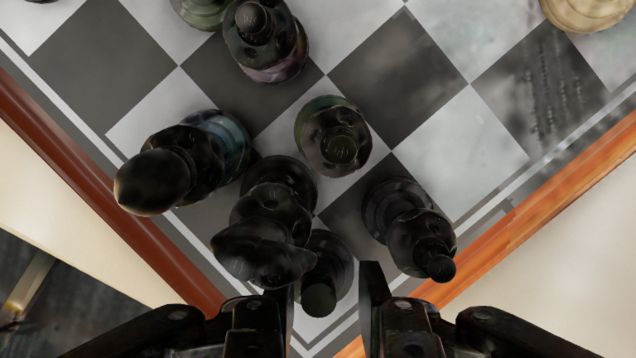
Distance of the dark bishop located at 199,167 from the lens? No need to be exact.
13 cm.

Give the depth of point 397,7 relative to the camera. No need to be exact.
17 cm.

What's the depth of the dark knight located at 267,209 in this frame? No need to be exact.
13 cm.

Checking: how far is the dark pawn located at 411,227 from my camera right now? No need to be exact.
14 cm.

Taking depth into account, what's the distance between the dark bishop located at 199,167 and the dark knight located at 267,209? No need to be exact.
2 cm.

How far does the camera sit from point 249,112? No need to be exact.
18 cm.

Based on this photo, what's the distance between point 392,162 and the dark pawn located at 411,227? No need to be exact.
5 cm.

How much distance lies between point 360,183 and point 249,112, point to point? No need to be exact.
5 cm.

